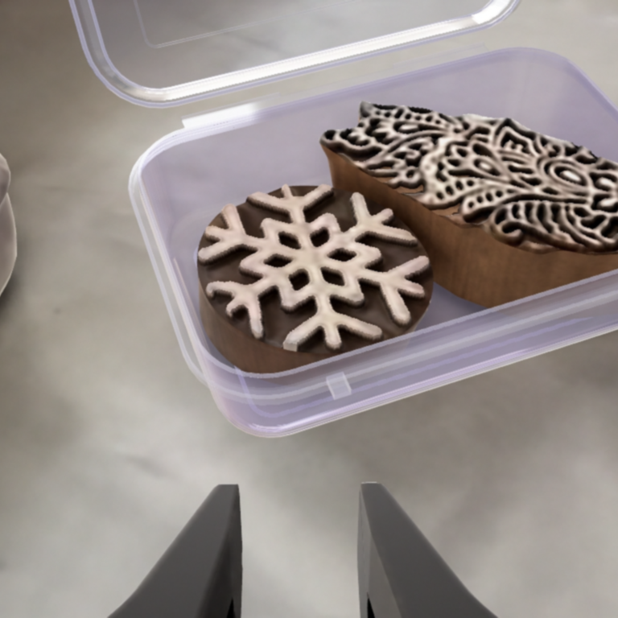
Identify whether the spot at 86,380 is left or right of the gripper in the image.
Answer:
Confirmed: left.
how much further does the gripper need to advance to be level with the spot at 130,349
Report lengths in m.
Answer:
About 0.113 m along the axis.
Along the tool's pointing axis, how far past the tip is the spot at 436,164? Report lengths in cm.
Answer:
About 13.3 cm.
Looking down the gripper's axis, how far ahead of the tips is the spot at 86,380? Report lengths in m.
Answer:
The spot at 86,380 is 0.104 m ahead.
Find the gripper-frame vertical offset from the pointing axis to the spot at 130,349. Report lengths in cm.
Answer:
Go 4.3 cm down.
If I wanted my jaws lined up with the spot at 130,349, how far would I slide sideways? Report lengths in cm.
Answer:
It's 4.6 cm to the left.
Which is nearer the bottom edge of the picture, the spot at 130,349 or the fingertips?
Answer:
The fingertips are nearer the bottom of the picture than the spot at 130,349.
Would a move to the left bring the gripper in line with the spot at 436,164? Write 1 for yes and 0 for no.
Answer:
0
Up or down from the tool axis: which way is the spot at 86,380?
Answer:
Go down.
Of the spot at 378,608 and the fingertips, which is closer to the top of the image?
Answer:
The fingertips are closer to the top edge than the spot at 378,608.
